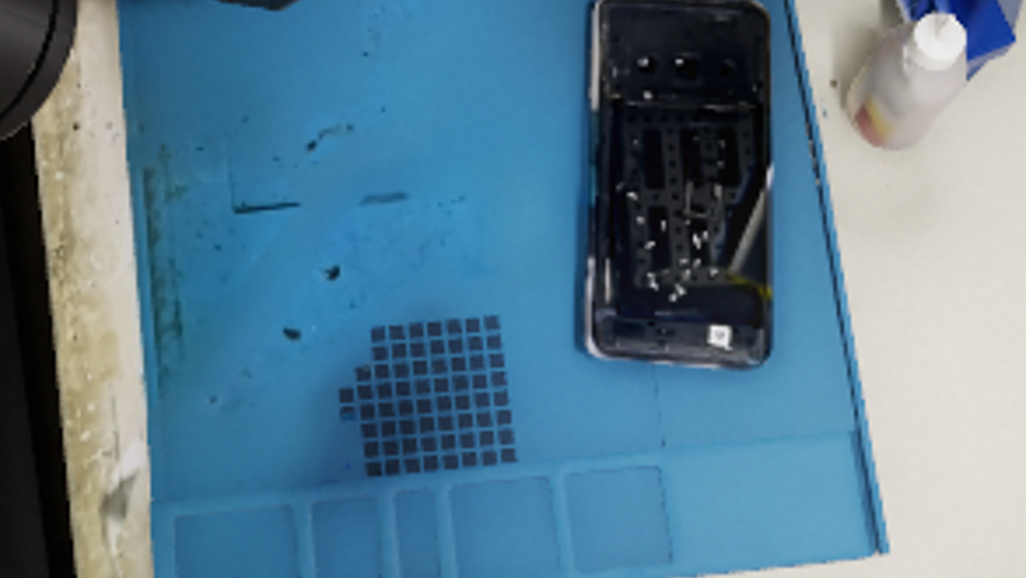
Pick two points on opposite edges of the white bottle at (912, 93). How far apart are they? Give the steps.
Actual span: about 3.6 cm
Edge pixels: (865, 63), (941, 112)
Span in pixels = sqrt((941 - 865)^2 + (112 - 63)^2) = 90 px
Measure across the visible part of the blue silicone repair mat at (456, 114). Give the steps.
Actual span: about 29.4 cm
Edge pixels: (126, 147), (808, 79)
Span in pixels = sqrt((808 - 126)^2 + (147 - 79)^2) = 685 px
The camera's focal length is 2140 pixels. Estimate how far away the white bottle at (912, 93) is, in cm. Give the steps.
Depth = focal length * actual span / span in pixels = 2140 * 3.6 / 90 = 85.6 cm
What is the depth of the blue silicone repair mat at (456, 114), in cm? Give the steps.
Depth = focal length * actual span / span in pixels = 2140 * 29.4 / 685 = 91.8 cm
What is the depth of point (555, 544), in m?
0.857
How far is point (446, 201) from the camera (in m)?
0.905
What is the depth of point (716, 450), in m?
0.868
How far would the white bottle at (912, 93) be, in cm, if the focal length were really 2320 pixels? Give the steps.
Depth = focal length * actual span / span in pixels = 2320 * 3.6 / 90 = 92.8 cm
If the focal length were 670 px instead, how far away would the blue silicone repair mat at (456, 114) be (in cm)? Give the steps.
Depth = focal length * actual span / span in pixels = 670 * 29.4 / 685 = 28.8 cm
